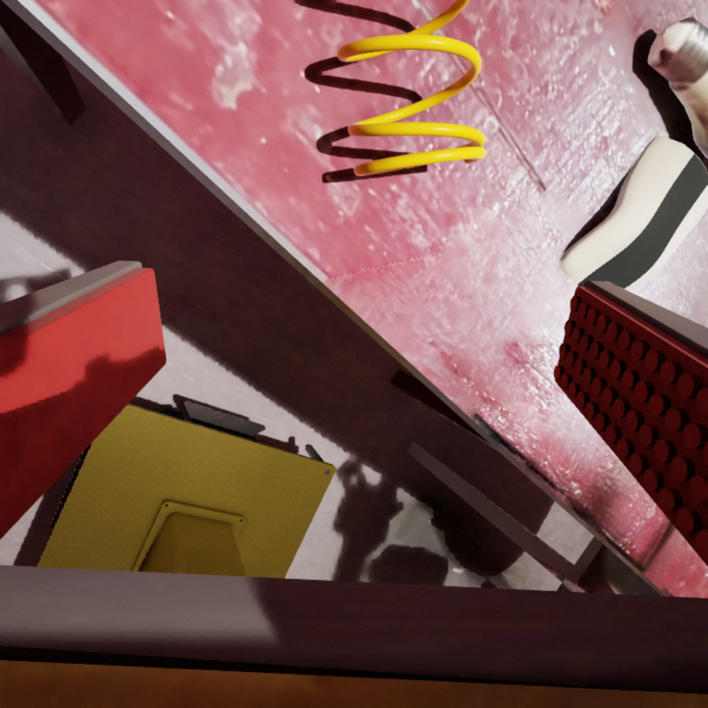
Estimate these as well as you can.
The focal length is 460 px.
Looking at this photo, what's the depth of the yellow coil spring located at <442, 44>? 149 mm
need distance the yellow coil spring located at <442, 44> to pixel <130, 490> 950 mm
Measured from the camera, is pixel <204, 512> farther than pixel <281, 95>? yes
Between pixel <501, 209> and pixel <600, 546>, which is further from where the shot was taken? pixel <600, 546>
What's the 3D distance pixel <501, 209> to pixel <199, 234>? 1001 mm
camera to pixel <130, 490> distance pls 893 mm
